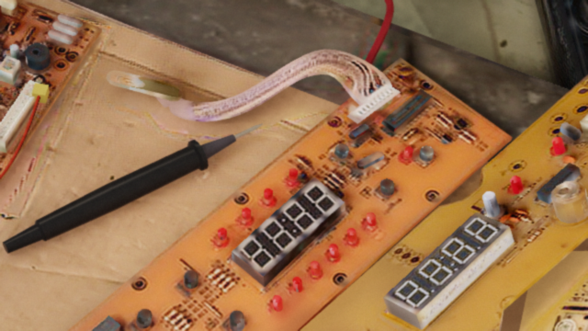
The z-distance from the camera to the black multimeter probe @ 199,156 is 0.643 m.
The distance from the camera to pixel 400,120 is 0.665 m.
The distance separating pixel 400,120 and pixel 221,276 is roughly 0.112 m.
Looking through the camera, pixel 221,276 is about 0.614 m away.
